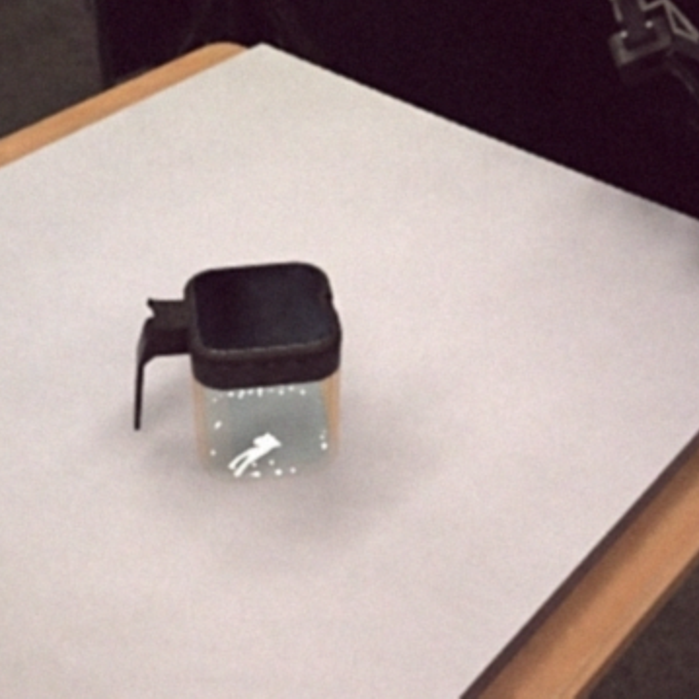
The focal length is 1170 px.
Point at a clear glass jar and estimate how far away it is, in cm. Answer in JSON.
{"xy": [271, 411], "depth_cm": 58.0}
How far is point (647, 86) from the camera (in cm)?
183.1
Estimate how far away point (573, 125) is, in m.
1.957
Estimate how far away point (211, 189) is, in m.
0.833
